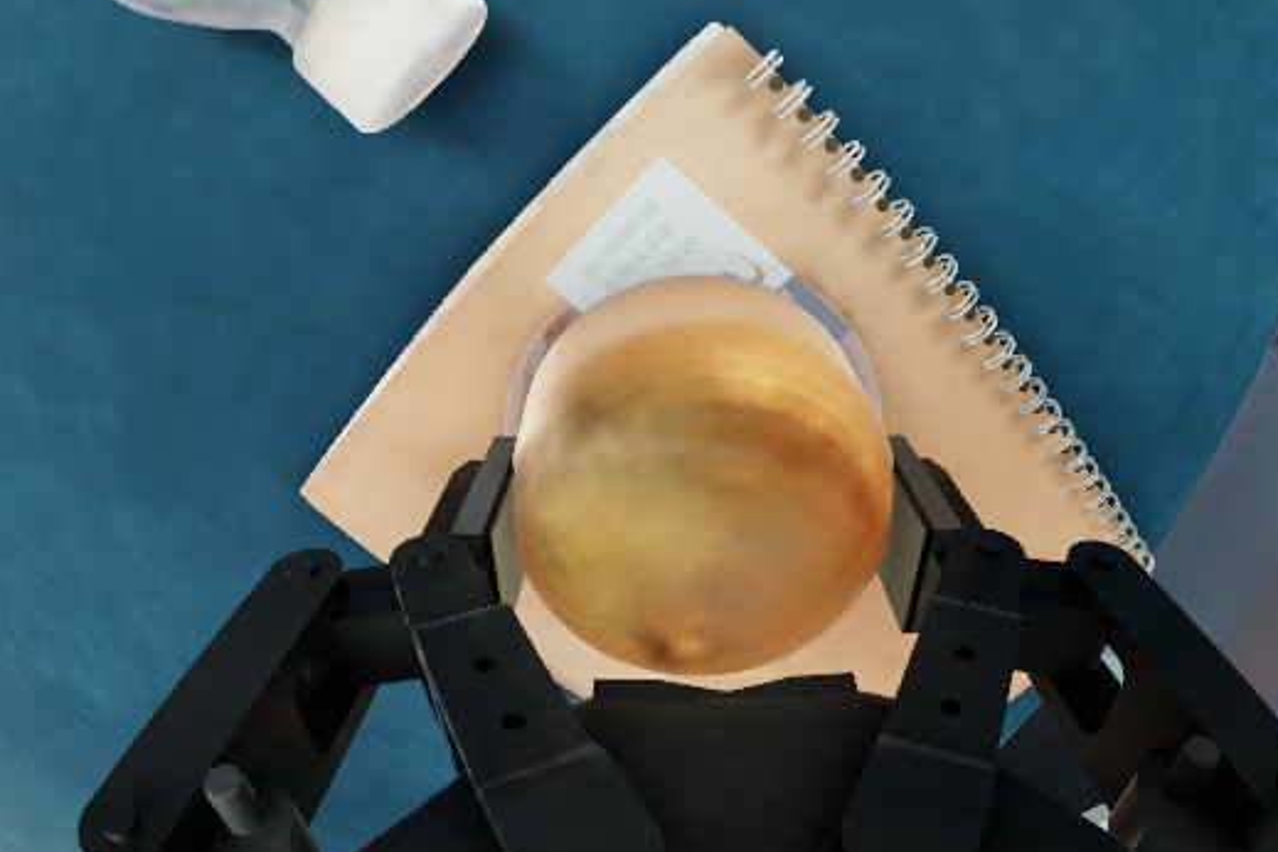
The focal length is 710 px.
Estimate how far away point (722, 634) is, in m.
0.119
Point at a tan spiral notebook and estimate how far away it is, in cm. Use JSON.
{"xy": [791, 213], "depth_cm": 14.3}
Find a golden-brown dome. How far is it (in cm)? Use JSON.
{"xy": [762, 530], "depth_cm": 11.2}
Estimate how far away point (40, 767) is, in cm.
23.6
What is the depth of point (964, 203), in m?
0.151
